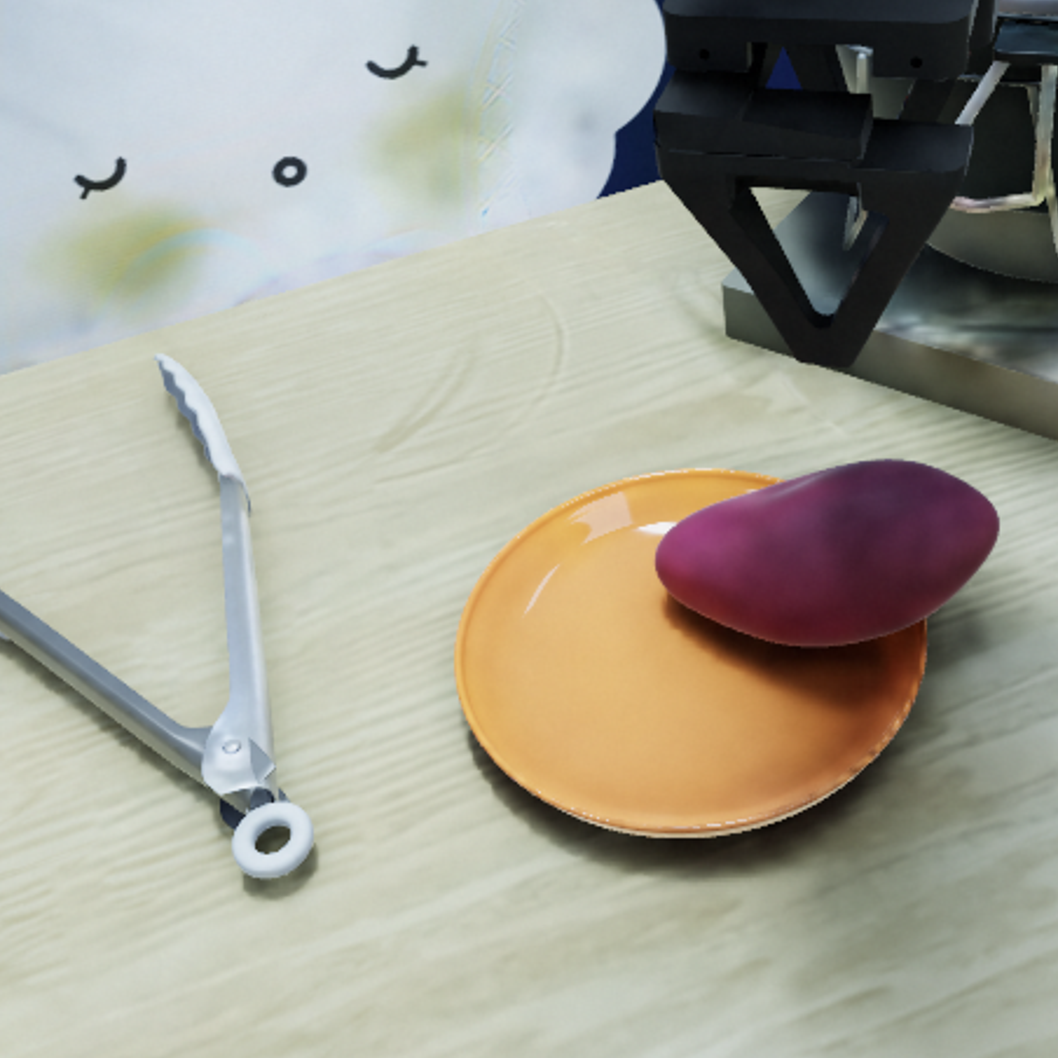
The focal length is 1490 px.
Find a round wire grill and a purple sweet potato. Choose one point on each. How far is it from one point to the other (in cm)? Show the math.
Round wire grill: at (1040, 3), depth ~ 43.3 cm
Purple sweet potato: at (764, 576), depth ~ 45.7 cm
Difference in the image plane ~ 18.7 cm
Depth difference = 45.7 - 43.3 = 2.4 cm
Total distance = sqrt(difference in the image plane**2 + depth difference**2) = sqrt(18.7**2 + 2.4**2) = 18.9 cm
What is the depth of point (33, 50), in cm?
59.2
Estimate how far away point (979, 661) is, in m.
0.48
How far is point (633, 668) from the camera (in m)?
0.49
